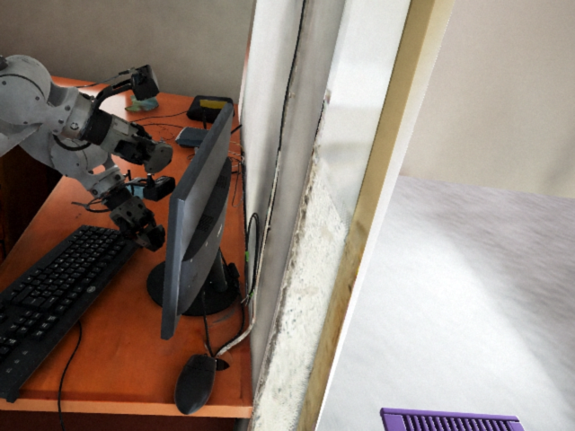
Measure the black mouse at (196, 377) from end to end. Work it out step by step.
Actual span ~ 10.4 cm
Endpoints: (187, 414), (202, 354)
Span in the image = sqrt((202 - 187)**2 + (414 - 354)**2) = 62 px
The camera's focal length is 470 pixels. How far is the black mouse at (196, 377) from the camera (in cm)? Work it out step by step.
Depth = focal length * actual span / span in the image = 470 * 10.4 / 62 = 78.8 cm
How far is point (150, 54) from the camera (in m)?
2.10
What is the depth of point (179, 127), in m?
1.78
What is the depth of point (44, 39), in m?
2.02
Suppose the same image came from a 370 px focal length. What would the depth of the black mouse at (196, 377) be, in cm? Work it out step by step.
Depth = focal length * actual span / span in the image = 370 * 10.4 / 62 = 62.1 cm
